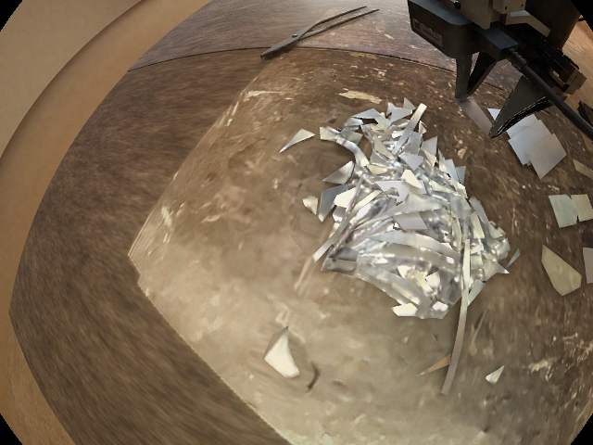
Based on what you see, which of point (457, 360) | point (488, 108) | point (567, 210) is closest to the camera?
point (457, 360)

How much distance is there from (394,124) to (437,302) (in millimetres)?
224

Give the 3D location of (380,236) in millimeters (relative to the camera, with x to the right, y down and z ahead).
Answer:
(80, 14, 223)

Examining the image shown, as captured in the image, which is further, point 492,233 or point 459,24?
point 492,233

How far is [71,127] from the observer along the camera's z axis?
1.945 feet

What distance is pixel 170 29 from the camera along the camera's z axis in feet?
2.422

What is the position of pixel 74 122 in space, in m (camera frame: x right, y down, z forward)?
(-0.856, -0.384, 0.601)

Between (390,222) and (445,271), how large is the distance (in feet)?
0.250

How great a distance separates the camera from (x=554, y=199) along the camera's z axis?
19.8 centimetres

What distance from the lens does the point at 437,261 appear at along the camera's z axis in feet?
0.692

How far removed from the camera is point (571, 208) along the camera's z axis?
0.611 ft

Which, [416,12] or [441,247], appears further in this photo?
[441,247]

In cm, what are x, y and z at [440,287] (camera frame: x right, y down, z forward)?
(14.1, 6.4, 20.3)

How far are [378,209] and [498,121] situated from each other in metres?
0.146

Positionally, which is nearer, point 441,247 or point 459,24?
point 459,24

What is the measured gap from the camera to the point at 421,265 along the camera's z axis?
0.700ft

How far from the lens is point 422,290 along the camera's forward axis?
0.675 ft

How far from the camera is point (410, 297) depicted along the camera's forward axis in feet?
0.663

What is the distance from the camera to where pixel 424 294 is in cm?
20.4

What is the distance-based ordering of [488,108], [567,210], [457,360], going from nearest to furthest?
[457,360]
[567,210]
[488,108]

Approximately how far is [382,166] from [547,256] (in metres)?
0.245

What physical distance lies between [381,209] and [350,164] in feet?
0.225

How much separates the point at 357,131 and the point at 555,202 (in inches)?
12.13
